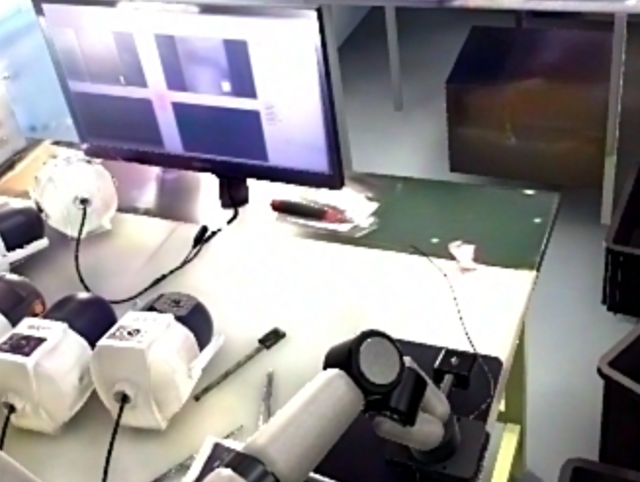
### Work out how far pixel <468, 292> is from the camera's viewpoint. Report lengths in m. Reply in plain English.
Looks like 1.28 m.

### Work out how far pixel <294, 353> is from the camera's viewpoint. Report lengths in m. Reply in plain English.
Looks like 1.23 m.

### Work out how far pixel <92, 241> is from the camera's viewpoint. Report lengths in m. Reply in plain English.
Looks like 1.53 m.

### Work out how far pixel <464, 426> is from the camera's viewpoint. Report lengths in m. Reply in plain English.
Looks like 0.92 m.

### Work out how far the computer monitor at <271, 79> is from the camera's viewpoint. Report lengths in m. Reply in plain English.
Looks like 1.35 m.

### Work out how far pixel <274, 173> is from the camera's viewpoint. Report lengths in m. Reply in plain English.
Looks like 1.47 m.

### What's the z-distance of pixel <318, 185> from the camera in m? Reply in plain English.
I'd say 1.45 m.

